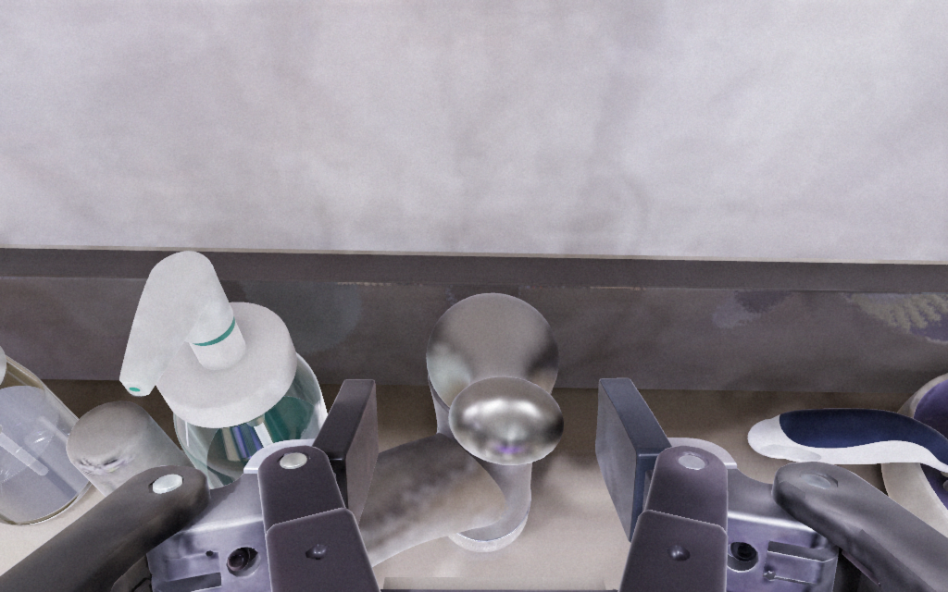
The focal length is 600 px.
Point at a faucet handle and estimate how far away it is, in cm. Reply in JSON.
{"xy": [475, 376], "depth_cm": 16.6}
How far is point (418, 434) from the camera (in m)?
0.37
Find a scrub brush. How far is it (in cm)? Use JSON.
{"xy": [885, 438], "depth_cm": 30.3}
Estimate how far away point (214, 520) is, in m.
0.10
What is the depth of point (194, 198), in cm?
29.6
